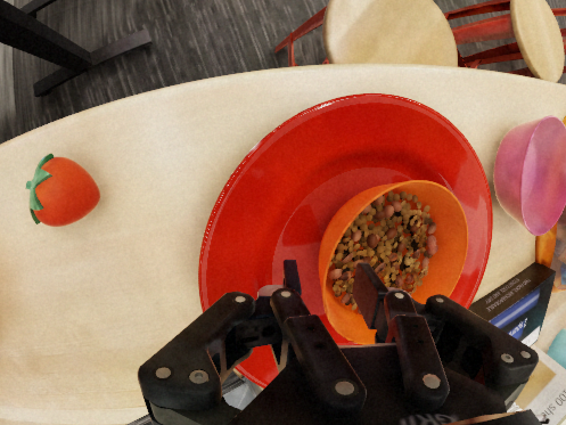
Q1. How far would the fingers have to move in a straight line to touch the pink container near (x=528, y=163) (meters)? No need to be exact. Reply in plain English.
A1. Straight-line range from the fingertips to the pink container near (x=528, y=163): 0.28 m.

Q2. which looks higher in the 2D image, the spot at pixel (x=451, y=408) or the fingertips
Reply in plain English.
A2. The fingertips are higher in the 2D image.

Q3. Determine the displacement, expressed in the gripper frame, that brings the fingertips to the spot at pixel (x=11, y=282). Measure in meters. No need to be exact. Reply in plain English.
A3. Seen from the gripper's frame, the fingertips reach the spot at pixel (x=11, y=282) by moving 0.25 m left, 0.02 m down and 0.01 m forward.

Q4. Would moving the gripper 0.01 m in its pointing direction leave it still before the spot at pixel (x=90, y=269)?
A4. yes

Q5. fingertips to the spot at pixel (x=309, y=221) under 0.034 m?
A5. no

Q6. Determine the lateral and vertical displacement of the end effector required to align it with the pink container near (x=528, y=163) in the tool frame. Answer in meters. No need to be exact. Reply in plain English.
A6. The sideways and vertical offset from the gripper's axis to the pink container near (x=528, y=163) is 0.25 m right and 0.07 m up.

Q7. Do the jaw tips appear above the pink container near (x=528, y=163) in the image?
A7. No.

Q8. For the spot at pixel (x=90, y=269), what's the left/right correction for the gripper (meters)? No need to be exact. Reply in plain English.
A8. Measured left/right from the fingertips, the spot at pixel (x=90, y=269) sits 0.17 m left.

